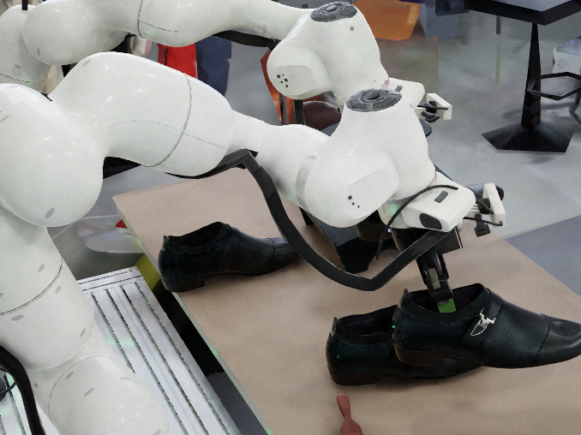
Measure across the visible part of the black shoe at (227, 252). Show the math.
Real size ≈ 10.0 cm
Edge pixels: (221, 221), (232, 274)
Size in pixels = √((232 − 221)² + (274 − 221)²) = 54 px
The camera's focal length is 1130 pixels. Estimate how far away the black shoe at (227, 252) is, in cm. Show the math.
Depth = focal length × real size ÷ size in pixels = 1130 × 10.0 ÷ 54 = 209.3 cm
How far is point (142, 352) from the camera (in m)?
2.07
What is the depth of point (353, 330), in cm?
174.0
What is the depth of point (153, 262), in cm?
211.0
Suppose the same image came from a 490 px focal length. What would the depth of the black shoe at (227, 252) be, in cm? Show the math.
Depth = focal length × real size ÷ size in pixels = 490 × 10.0 ÷ 54 = 90.7 cm
